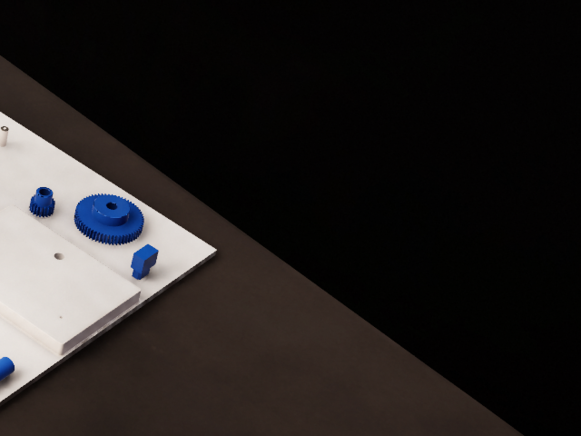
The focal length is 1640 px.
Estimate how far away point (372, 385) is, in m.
1.41
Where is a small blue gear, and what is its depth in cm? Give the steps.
Position in the image: (41, 198)
Edges: (39, 216), (45, 187)
Apparent size = sqrt((45 - 39)**2 + (216 - 187)**2) = 30 px
Real size ~ 2.7 cm
Distance from the camera = focal length * real size / apparent size = 1640 * 2.7 / 30 = 147.6 cm
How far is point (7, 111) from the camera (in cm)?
161.0
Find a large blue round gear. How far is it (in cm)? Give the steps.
Position in the image: (103, 212)
Edges: (75, 210), (142, 227)
Apparent size = sqrt((142 - 75)**2 + (227 - 210)**2) = 69 px
Real size ~ 6.2 cm
Distance from the camera = focal length * real size / apparent size = 1640 * 6.2 / 69 = 147.4 cm
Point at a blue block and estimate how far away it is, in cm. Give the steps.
Position in the image: (142, 269)
Edges: (133, 276), (152, 246)
Apparent size = sqrt((152 - 133)**2 + (276 - 246)**2) = 36 px
Real size ~ 3.2 cm
Distance from the camera = focal length * real size / apparent size = 1640 * 3.2 / 36 = 145.8 cm
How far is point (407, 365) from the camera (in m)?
1.44
